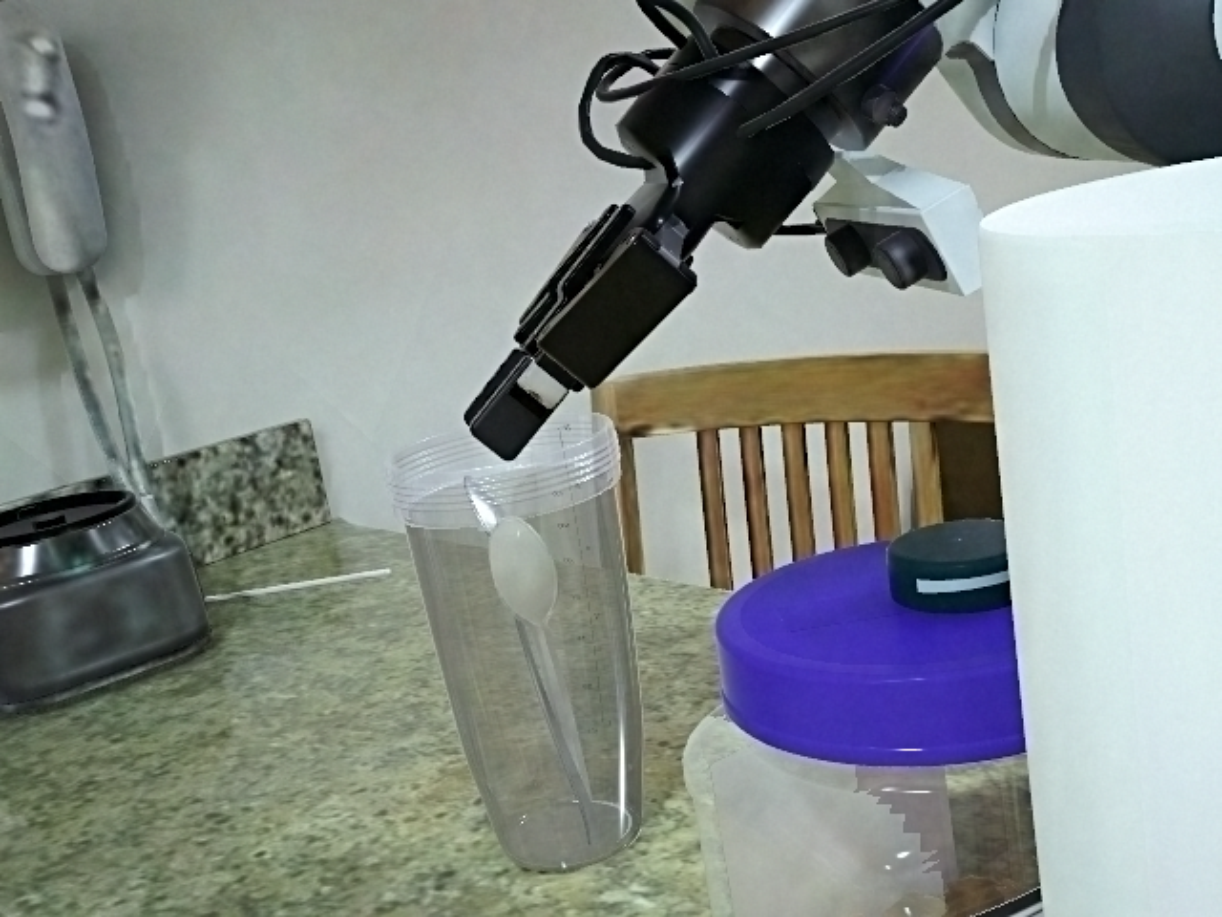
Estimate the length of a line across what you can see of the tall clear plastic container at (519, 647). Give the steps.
True size ≈ 8.6 cm
Endpoints: (437, 660), (633, 630)
Apparent size = √((633 − 437)² + (660 − 630)²) = 198 px
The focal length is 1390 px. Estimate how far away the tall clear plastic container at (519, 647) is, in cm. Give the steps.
Depth = focal length × true size ÷ apparent size = 1390 × 8.6 ÷ 198 = 60.4 cm
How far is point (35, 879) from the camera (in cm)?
69.4
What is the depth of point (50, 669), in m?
0.938
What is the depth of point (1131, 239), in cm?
19.3
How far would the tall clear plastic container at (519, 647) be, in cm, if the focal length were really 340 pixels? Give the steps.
Depth = focal length × true size ÷ apparent size = 340 × 8.6 ÷ 198 = 14.8 cm
